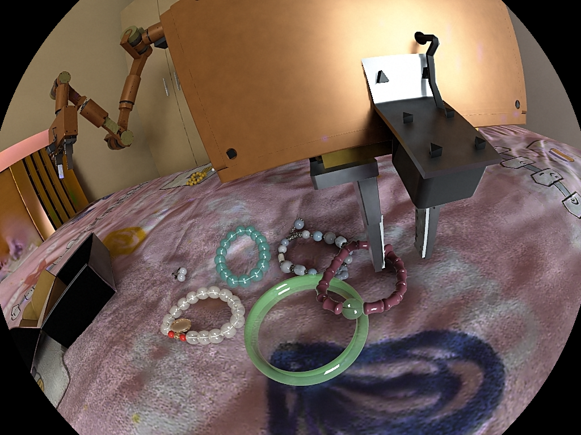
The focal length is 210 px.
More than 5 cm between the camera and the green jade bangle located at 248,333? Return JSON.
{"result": true}
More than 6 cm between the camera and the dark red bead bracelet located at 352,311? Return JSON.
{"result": true}
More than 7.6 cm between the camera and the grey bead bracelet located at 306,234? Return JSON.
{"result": true}
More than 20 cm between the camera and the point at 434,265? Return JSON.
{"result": false}
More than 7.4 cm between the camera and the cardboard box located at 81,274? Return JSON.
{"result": true}
